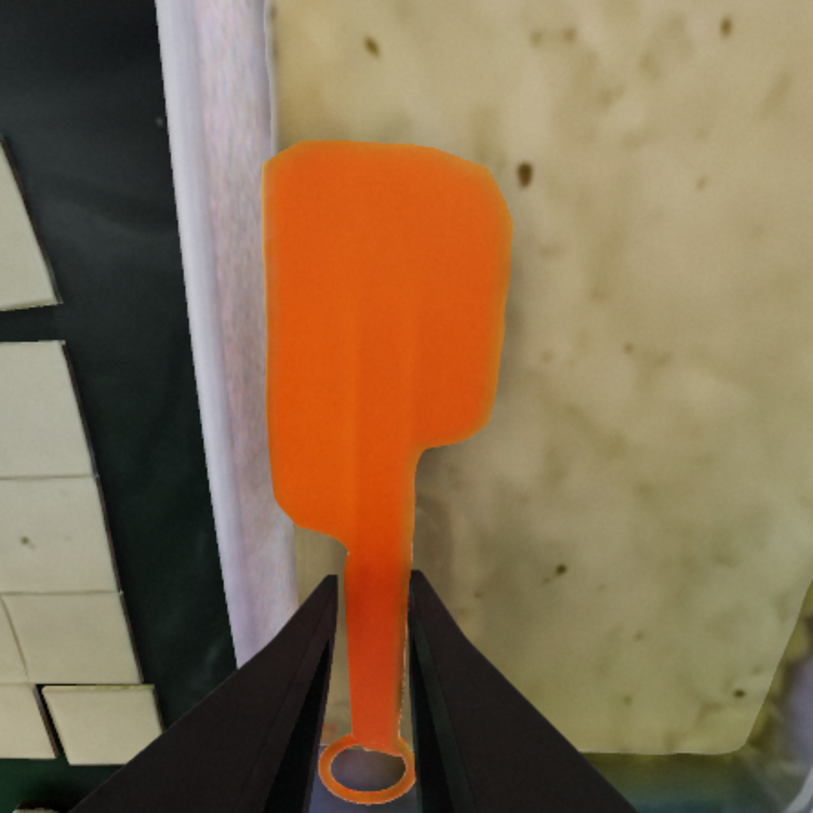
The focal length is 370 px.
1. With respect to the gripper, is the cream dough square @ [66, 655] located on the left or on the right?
left
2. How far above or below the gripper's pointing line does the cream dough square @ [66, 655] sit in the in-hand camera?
down: 8.0 cm
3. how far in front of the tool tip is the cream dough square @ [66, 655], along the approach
about 4.6 cm
